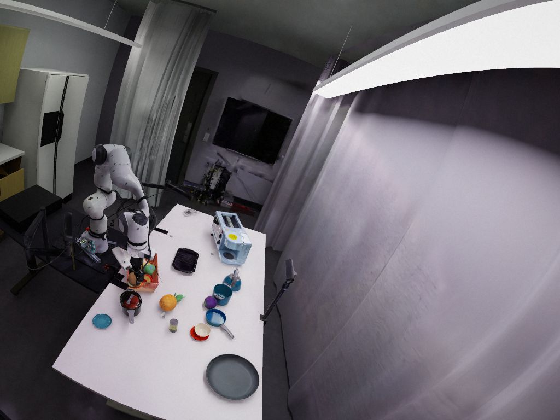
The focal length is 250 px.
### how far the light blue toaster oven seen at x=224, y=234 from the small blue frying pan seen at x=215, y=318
25.7 inches

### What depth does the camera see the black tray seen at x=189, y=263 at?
61.8 inches

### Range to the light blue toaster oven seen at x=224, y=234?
68.6 inches

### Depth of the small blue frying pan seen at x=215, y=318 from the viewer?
48.9 inches

